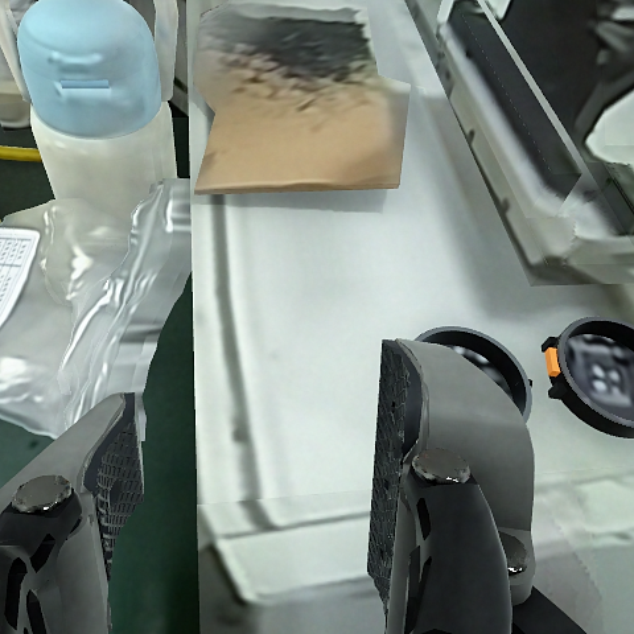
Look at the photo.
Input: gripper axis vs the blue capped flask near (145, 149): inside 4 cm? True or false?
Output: false
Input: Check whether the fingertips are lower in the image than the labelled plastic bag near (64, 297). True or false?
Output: true
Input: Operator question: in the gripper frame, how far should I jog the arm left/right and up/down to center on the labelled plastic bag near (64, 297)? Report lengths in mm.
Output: 127 mm left and 44 mm down
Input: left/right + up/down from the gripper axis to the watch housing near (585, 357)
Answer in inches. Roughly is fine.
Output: 5 in right and 1 in down
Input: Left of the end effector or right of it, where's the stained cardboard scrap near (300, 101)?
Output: right
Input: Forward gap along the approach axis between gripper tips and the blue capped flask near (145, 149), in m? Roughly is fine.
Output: 0.21 m
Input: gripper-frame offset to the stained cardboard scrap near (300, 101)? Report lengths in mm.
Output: 11 mm right, 63 mm up and 188 mm forward
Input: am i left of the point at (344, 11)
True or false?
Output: true
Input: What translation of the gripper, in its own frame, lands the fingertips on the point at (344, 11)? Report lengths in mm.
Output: 37 mm right, 111 mm up and 269 mm forward
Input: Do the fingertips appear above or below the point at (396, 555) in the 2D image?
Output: above
